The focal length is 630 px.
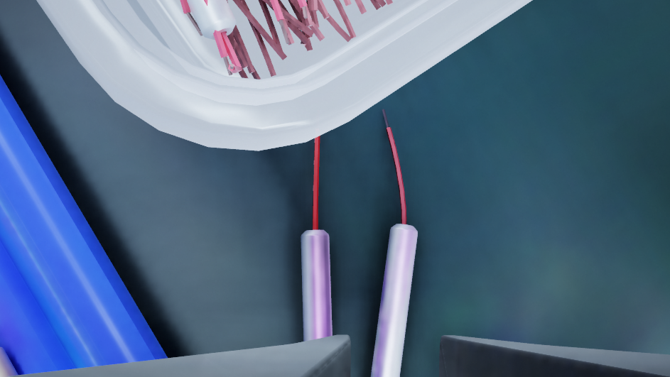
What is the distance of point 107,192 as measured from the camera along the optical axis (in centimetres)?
12.8

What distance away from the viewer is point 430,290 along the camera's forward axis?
0.454 ft

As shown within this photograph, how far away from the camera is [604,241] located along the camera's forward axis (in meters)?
0.148

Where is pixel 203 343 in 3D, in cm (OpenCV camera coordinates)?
(-2.7, 3.1, 12.8)

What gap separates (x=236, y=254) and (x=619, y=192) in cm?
9.2

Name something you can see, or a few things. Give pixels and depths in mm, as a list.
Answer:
- slim cylinder [391,339]: 129 mm

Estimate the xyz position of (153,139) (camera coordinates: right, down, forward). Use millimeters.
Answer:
(-38, -10, 131)

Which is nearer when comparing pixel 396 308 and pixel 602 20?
pixel 396 308

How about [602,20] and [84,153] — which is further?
[602,20]

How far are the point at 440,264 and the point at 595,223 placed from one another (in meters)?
0.040

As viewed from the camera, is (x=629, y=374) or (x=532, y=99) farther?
(x=532, y=99)

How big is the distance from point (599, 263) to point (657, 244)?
0.65 inches

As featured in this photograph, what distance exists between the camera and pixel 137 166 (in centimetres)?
12.9

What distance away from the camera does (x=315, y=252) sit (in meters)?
0.128

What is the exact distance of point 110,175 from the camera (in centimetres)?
12.8

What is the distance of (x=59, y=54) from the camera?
12.9 cm

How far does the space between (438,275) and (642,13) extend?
0.086 m

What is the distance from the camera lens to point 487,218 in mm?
143
